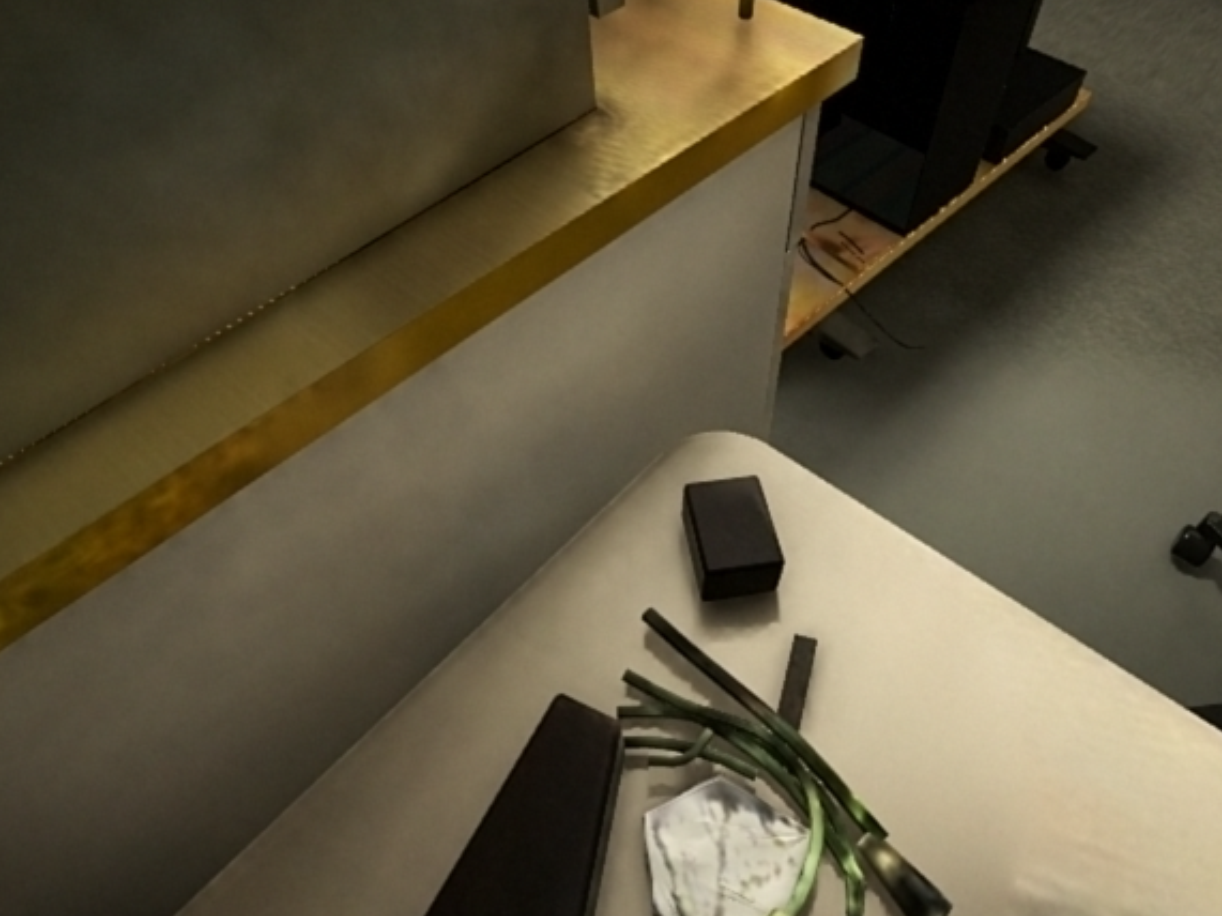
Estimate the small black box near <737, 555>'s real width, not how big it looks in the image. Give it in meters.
~0.049 m
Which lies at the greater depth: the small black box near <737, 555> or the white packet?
The small black box
